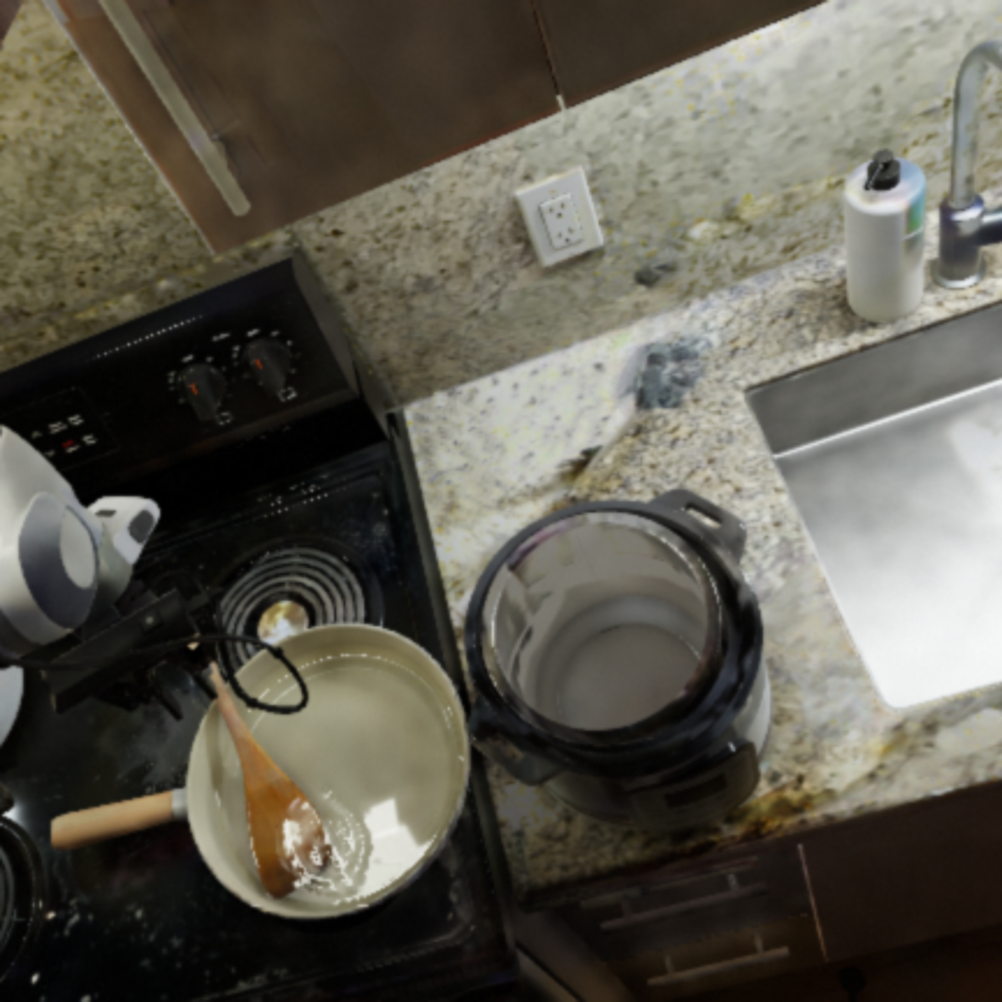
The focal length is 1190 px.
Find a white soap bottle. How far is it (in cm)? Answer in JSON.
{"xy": [877, 258], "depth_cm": 120.2}
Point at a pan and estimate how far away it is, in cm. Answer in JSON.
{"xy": [402, 708], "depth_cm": 117.6}
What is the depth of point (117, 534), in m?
1.002
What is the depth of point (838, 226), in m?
1.335
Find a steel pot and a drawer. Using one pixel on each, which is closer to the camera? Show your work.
Steel pot: pixel (564, 664), depth ≈ 117.7 cm
Drawer: pixel (768, 945), depth ≈ 153.1 cm
Compare the depths: 117.7 < 153.1
Answer: steel pot
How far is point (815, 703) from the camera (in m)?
1.109
